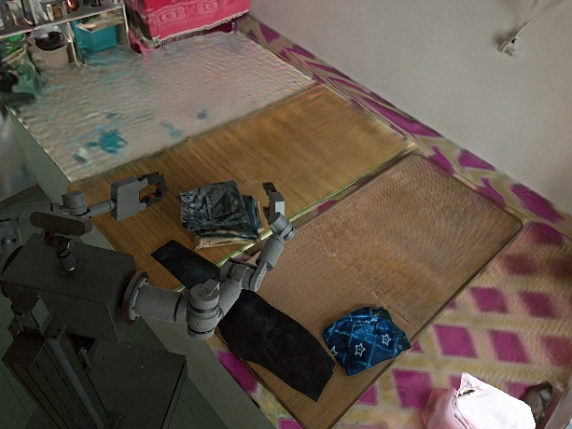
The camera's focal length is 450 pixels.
Which sits further from the lens, the dark trousers at <304, 371> or the folded jeans at <222, 209>?
The folded jeans.
Which is the more faraway one, point <196, 245> or point <276, 218>?
It's point <196, 245>.
Who's closer to the camera, the dark folded garment at <252, 233> or point <160, 20>?
The nearer one is the dark folded garment at <252, 233>.
By how much does the camera's distance to point <216, 244> exceed its distance to point <50, 352>? I need it in m.
I'd say 0.94 m.
is the blue patterned garment at <367, 333> further away than 1 m from cam
Yes or no?
yes
